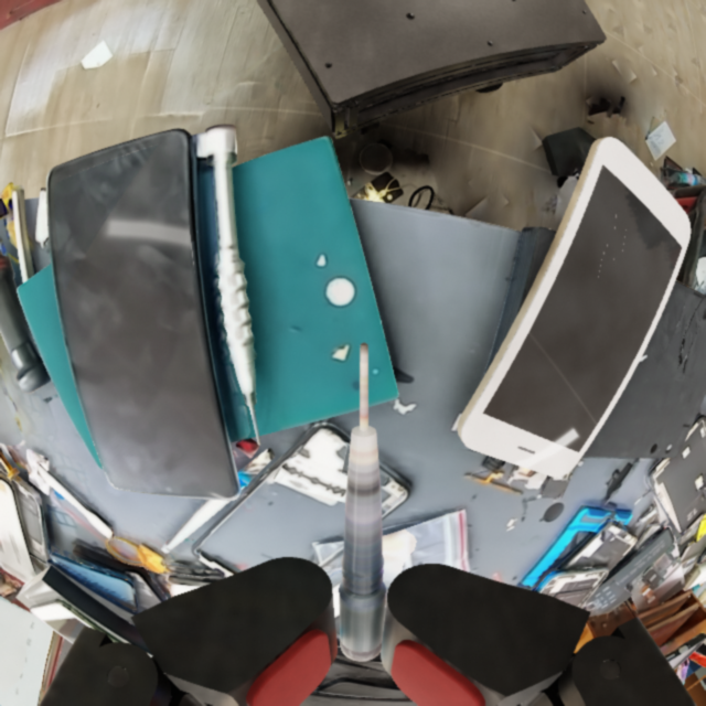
Question: Checking: how far is the point at (396, 595) from my camera right now?
(1) 8.1 cm
(2) 13.3 cm
(3) 5.0 cm
Answer: (1)

Question: I want to know how far the silver screwdriver at (239, 325) is from the camera.
(1) 6.6 cm
(2) 12.6 cm
Answer: (2)

Question: How far is the grey screwdriver at (366, 541) from where the picture was taken?
(1) 28.0 cm
(2) 51.3 cm
(3) 15.3 cm
(4) 8.3 cm
Answer: (4)

